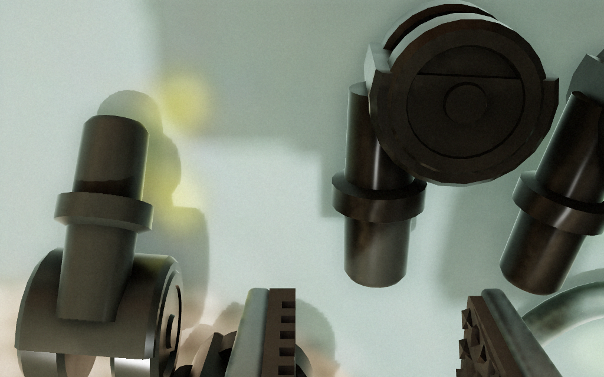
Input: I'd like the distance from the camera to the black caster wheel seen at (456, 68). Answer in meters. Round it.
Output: 0.11 meters
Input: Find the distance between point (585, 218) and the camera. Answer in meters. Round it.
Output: 0.13 meters
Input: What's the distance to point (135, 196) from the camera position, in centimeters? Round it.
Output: 13 centimeters
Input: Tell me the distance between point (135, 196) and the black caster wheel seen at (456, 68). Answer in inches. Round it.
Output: 3 inches
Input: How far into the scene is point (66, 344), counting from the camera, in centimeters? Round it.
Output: 13 centimeters
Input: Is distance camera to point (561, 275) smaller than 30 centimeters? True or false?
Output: True
